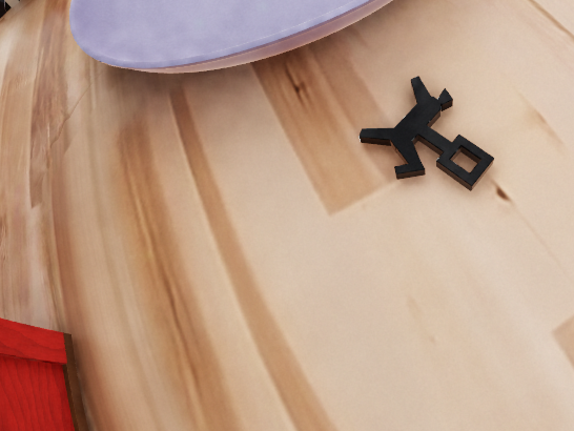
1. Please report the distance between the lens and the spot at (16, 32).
~12.1in
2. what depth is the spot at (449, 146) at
~5.3in
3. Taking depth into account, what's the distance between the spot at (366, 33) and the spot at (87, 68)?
~7.0in
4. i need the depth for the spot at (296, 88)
~6.8in
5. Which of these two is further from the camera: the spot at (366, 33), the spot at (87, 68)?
The spot at (87, 68)
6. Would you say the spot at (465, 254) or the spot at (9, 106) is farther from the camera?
The spot at (9, 106)
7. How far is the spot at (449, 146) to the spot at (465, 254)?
~1.5in
